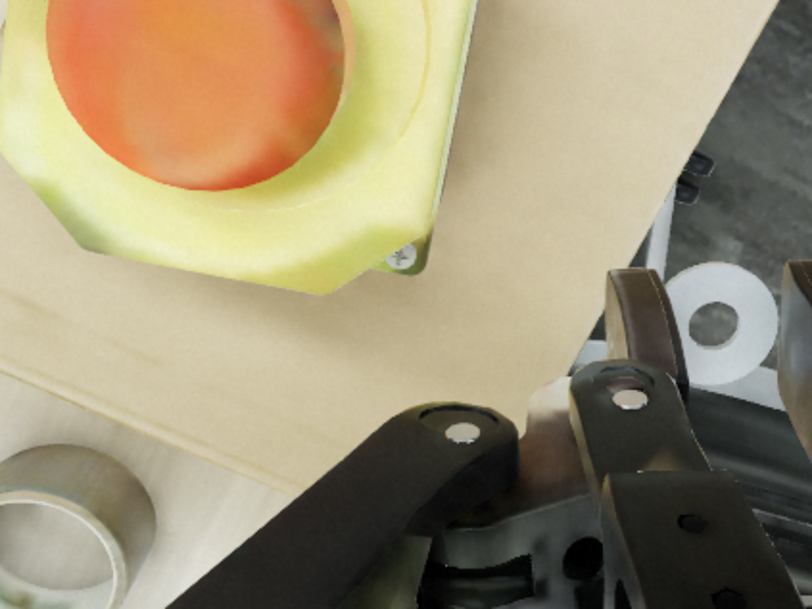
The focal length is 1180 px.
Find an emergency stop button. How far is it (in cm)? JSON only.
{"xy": [141, 66], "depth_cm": 16.6}
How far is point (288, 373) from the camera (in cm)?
28.2
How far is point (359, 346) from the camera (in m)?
0.281
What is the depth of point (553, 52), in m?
0.265
